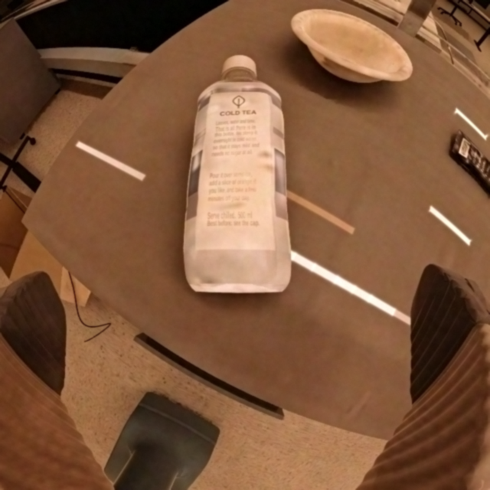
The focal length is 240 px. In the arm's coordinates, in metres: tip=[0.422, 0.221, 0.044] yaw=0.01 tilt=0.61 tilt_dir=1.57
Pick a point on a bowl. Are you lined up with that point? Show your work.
Bowl: pixel (324, 37)
Where the gripper would land if lowered vertically: (235, 279)
Error right in the picture ≈ 0.109 m
Error up in the picture ≈ 0.298 m
Picture right, in the arm's axes = (cos(yaw), sin(yaw)) = (cos(0.01), sin(0.01)) = (1.000, 0.010)
Picture up, in the arm's axes = (-sin(yaw), cos(yaw)) = (-0.010, 1.000)
Move = error right × picture right + error up × picture up = 0.109 × (1.000, 0.010) + 0.298 × (-0.010, 1.000) = (0.106, 0.299) m
Goal = tip + move = (0.422, 0.221) + (0.106, 0.299) = (0.528, 0.520) m
Distance to move = √(0.106² + 0.299²) = 0.317 m
Lined up (within 0.02 m)? 0.317 ≥ 0.02, so no
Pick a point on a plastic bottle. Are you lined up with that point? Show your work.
Plastic bottle: pixel (236, 141)
Where the gripper would land if lowered vertically: (235, 279)
Error right in the picture ≈ 0.001 m
Error up in the picture ≈ 0.078 m
Picture right, in the arm's axes = (cos(yaw), sin(yaw)) = (cos(0.01), sin(0.01)) = (1.000, 0.010)
Picture up, in the arm's axes = (-sin(yaw), cos(yaw)) = (-0.010, 1.000)
Move = error right × picture right + error up × picture up = 0.001 × (1.000, 0.010) + 0.078 × (-0.010, 1.000) = (0.000, 0.078) m
Goal = tip + move = (0.422, 0.221) + (0.000, 0.078) = (0.422, 0.299) m
Distance to move = √(0.000² + 0.078²) = 0.078 m
Lined up (within 0.02 m)? 0.078 ≥ 0.02, so no
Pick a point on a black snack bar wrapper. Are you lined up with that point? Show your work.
Black snack bar wrapper: pixel (464, 145)
Where the gripper would land if lowered vertically: (235, 279)
Error right in the picture ≈ 0.288 m
Error up in the picture ≈ 0.154 m
Picture right, in the arm's axes = (cos(yaw), sin(yaw)) = (cos(0.01), sin(0.01)) = (1.000, 0.010)
Picture up, in the arm's axes = (-sin(yaw), cos(yaw)) = (-0.010, 1.000)
Move = error right × picture right + error up × picture up = 0.288 × (1.000, 0.010) + 0.154 × (-0.010, 1.000) = (0.286, 0.157) m
Goal = tip + move = (0.422, 0.221) + (0.286, 0.157) = (0.708, 0.378) m
Distance to move = √(0.286² + 0.157²) = 0.326 m
Lined up (within 0.02 m)? 0.326 ≥ 0.02, so no
